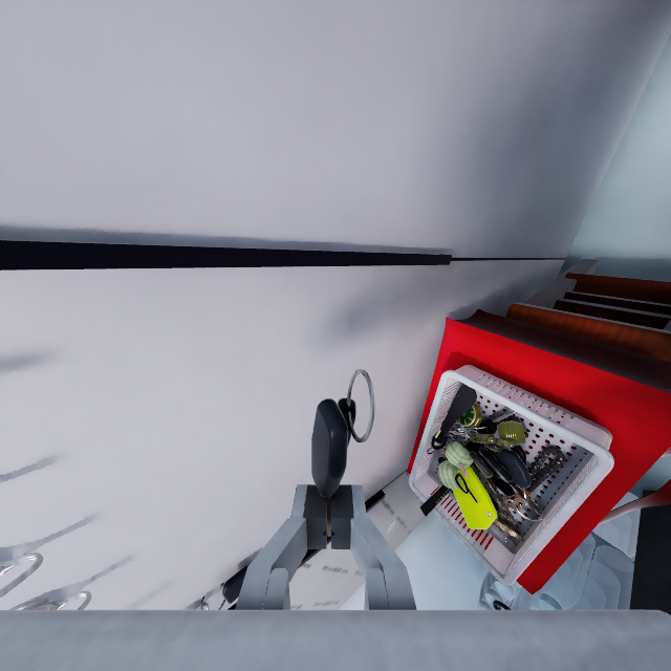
Input: From the camera, how far is the white plastic basket seen at (x=589, y=472)? [cm]
Output: 19.8
Input: Need to know if the car keys seen at (x=490, y=468) is further from the camera than the spot at pixel (x=242, y=95).
Output: Yes
Input: how far away is the spot at pixel (x=397, y=138) from the camera in this shot
[cm]
Output: 18.2
Input: The spot at pixel (x=420, y=306) nearer to the lens than the spot at pixel (x=105, y=51)?
Output: No
Input: How much is the distance from the white plastic basket seen at (x=589, y=472) to the keychain seen at (x=475, y=517)? [cm]
Output: 17.2
Input: How far from the camera would you say the keychain seen at (x=475, y=517) is? [cm]
Output: 30.9
